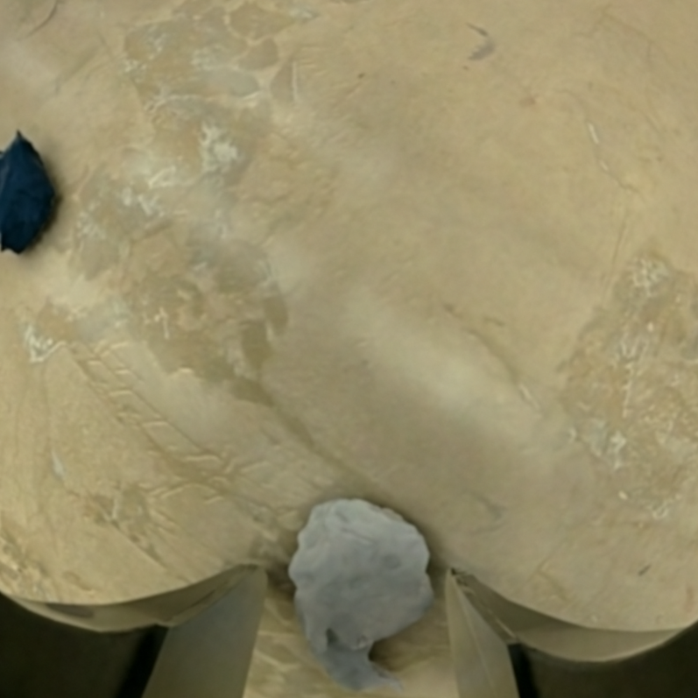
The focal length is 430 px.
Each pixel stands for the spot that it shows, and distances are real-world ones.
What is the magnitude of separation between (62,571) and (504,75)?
0.259 metres

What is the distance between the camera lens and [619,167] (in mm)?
125

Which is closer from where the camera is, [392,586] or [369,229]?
[392,586]

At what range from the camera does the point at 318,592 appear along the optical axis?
0.349ft

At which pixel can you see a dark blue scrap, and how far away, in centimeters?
(20, 200), 12.1 centimeters

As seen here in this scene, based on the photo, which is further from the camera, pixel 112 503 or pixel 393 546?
pixel 112 503

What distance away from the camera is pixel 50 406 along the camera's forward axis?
0.135 m

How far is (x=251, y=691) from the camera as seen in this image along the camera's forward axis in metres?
0.128

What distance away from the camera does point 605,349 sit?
12.4 centimetres

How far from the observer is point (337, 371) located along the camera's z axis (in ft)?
0.424

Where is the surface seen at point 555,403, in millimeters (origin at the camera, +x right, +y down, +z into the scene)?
(64, 19, 125)

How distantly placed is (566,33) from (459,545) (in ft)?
0.655

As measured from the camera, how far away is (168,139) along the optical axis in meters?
0.136

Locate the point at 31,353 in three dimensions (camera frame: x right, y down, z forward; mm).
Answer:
(-122, 8, 136)

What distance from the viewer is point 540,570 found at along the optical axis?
0.405 feet

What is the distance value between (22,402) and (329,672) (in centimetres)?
14.4

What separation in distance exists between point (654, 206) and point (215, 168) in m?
0.161
